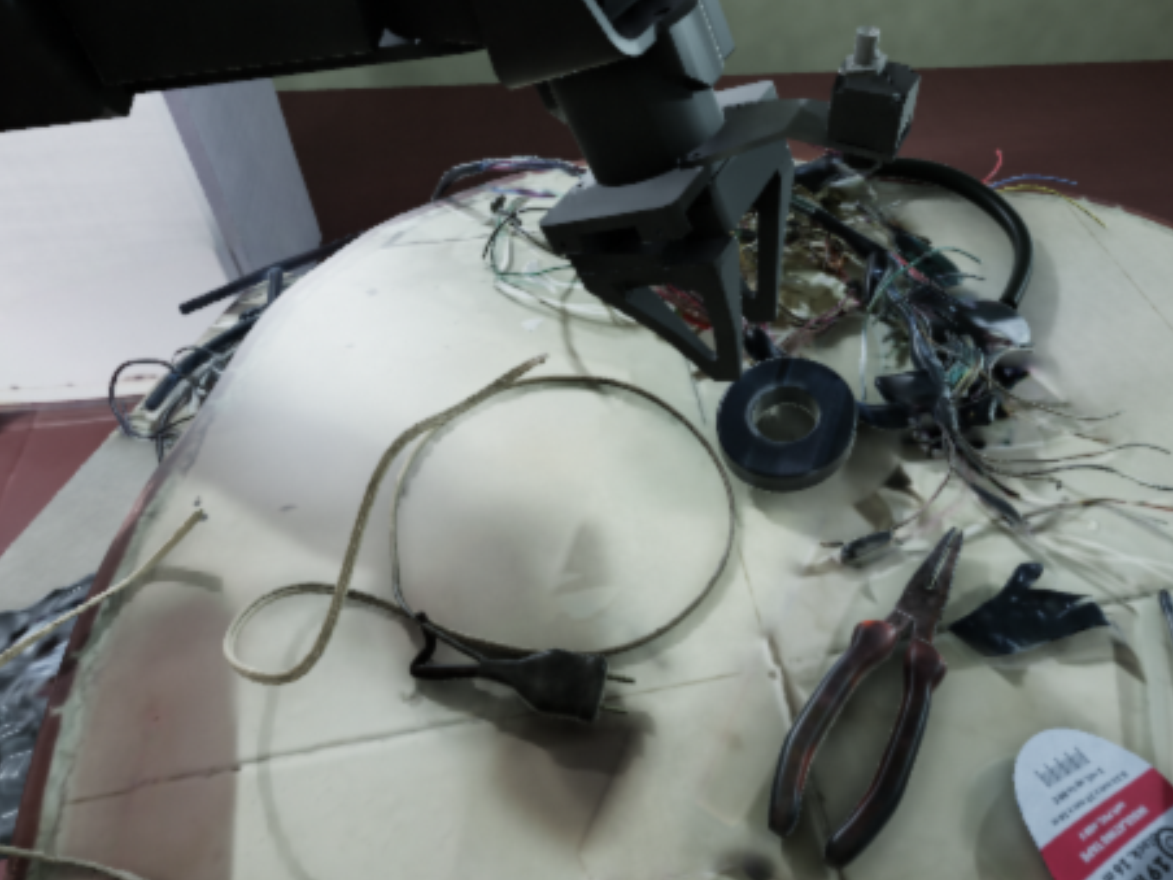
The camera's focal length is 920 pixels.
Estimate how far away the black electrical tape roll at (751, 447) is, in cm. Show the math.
Actual span ~ 7.0 cm
Edges: (716, 424), (856, 424)
Apparent span = 856 - 716 = 140 px
Depth = focal length * actual span / apparent span = 920 * 7.0 / 140 = 46.0 cm
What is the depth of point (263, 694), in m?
0.38
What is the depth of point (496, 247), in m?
0.60
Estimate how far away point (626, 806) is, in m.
0.35
